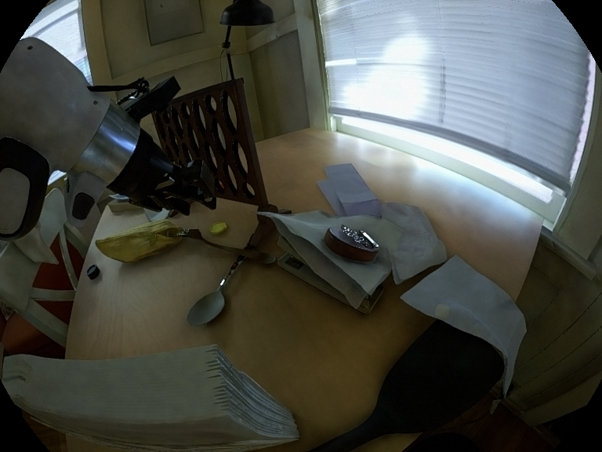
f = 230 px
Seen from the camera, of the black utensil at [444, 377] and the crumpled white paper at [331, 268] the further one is the crumpled white paper.
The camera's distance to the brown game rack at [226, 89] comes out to 0.258 metres.
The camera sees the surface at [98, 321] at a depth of 0.253 metres.
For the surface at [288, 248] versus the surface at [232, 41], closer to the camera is the surface at [288, 248].
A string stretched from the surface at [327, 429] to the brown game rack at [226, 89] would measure 0.394 metres.
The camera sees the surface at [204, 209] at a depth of 0.484 metres.
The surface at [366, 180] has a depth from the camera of 0.496 metres.
